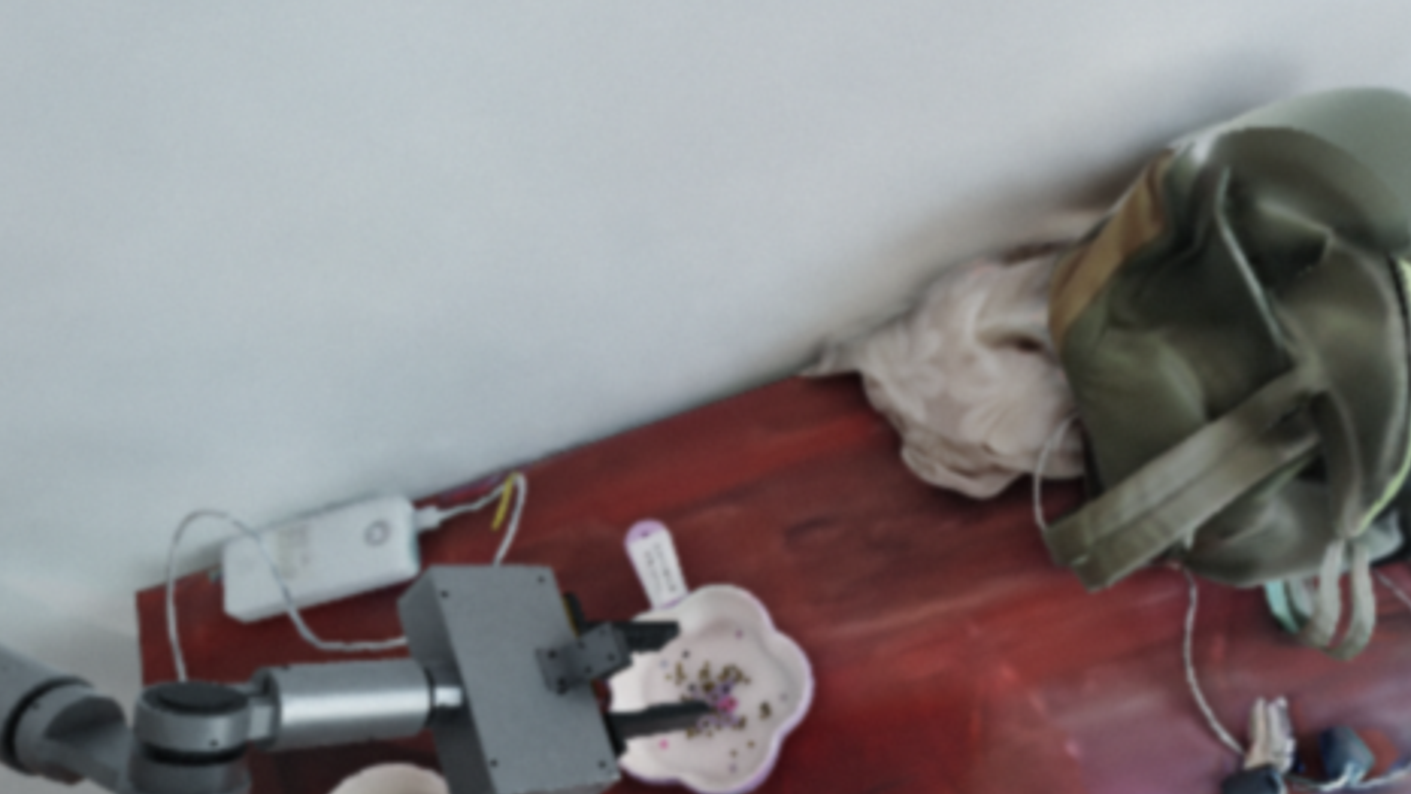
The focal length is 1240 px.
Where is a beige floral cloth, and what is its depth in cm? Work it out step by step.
Position in the image: (997, 416)
Edge pixels: (935, 284), (982, 496)
Apparent size = sqrt((982 - 935)**2 + (496 - 284)**2) = 217 px
Physical size ~ 16.1 cm
Depth = focal length * physical size / apparent size = 1240 * 16.1 / 217 = 92.0 cm
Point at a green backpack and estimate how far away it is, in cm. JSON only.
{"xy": [1376, 350], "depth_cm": 74.5}
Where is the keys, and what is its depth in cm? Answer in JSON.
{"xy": [1279, 750], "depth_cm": 82.0}
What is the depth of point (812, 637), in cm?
90.4
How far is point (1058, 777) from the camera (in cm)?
84.6
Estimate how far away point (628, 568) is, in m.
0.943
